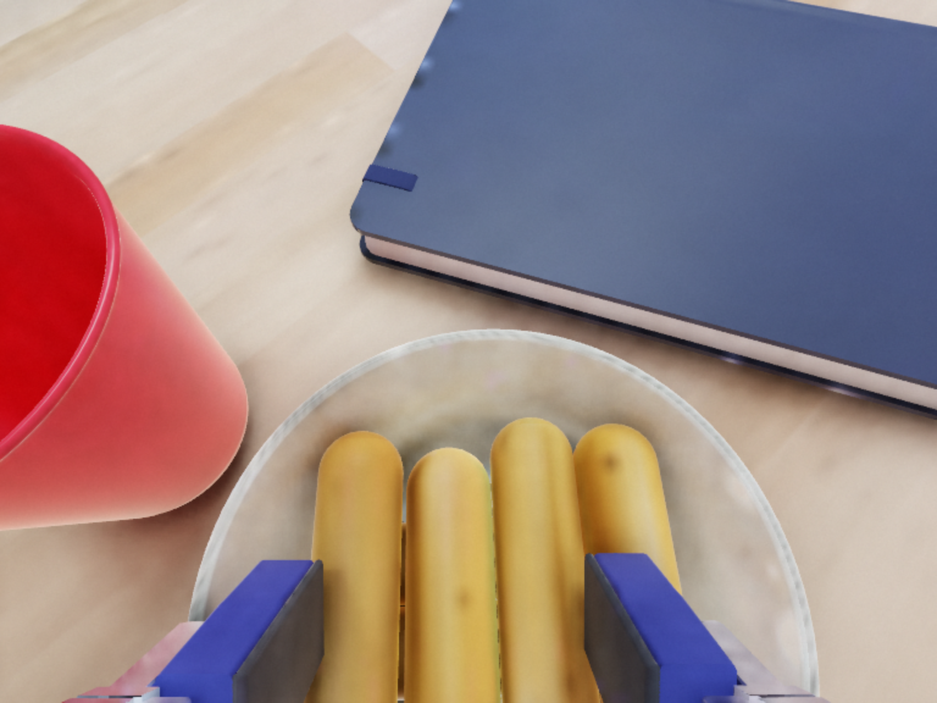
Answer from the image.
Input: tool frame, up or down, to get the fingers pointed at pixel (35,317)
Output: Up.
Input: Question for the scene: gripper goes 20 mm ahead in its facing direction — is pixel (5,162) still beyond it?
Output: No.
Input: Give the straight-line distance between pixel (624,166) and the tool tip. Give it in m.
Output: Approx. 0.138 m.
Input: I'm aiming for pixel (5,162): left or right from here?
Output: Left.
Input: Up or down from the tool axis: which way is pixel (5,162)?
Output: Up.
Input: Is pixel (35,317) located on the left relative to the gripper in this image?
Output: Yes.
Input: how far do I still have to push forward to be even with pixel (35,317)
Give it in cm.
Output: Approx. 4.2 cm.
